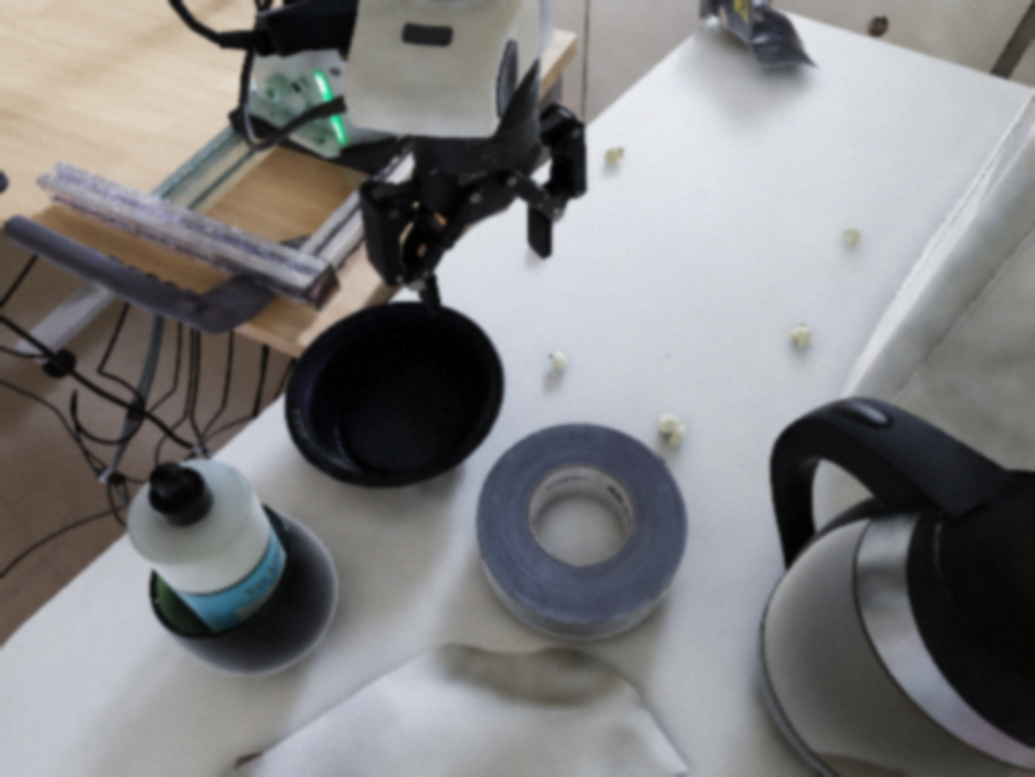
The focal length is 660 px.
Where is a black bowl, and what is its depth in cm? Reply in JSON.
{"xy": [362, 429], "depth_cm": 57.8}
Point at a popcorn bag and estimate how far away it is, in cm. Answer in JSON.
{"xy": [781, 37], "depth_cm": 80.0}
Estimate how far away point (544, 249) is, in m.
0.464
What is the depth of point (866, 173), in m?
0.739
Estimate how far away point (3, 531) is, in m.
1.362
